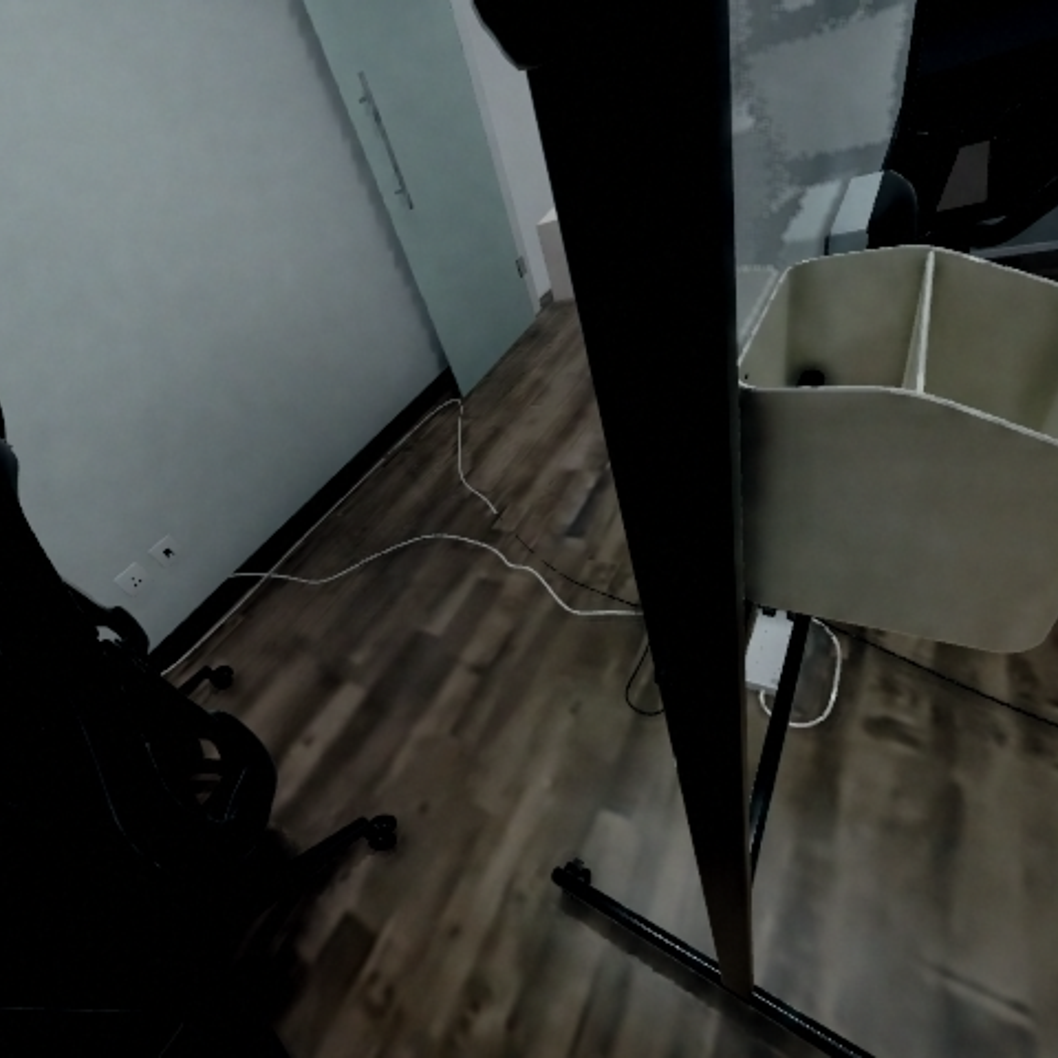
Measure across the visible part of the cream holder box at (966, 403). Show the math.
Real span: about 15.1 cm
Edges: (920, 636), (995, 262)
Span in the image = sqrt((995 - 920)^2 + (636 - 262)^2) = 381 px
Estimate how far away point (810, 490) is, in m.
0.178
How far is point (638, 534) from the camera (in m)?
0.182
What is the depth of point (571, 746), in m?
1.116
